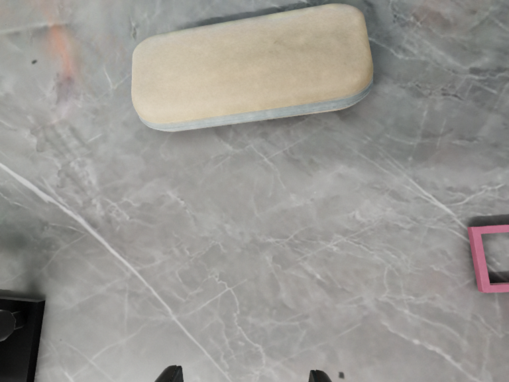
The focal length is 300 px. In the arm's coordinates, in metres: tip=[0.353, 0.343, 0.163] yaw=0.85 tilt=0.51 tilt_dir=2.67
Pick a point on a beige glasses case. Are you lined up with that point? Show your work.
Beige glasses case: at (169, 85)
Where the gripper would land: (278, 296)
Error right in the picture ≈ -0.076 m
Error up in the picture ≈ 0.145 m
Picture right, in the arm's axes = (cos(yaw), sin(yaw)) = (cos(0.85), sin(0.85)) = (0.660, 0.751)
Picture up, in the arm's axes = (-sin(yaw), cos(yaw)) = (-0.751, 0.660)
Move = error right * picture right + error up * picture up = -0.076 * (0.660, 0.751) + 0.145 * (-0.751, 0.660) = (-0.159, 0.039) m
Goal = tip + move = (0.353, 0.343) + (-0.159, 0.039) = (0.194, 0.382) m
Length of the move = sqrt((-0.159)^2 + 0.039^2) = 0.164 m
Lined up (within 0.02 m)? 0.164 >= 0.02, so no
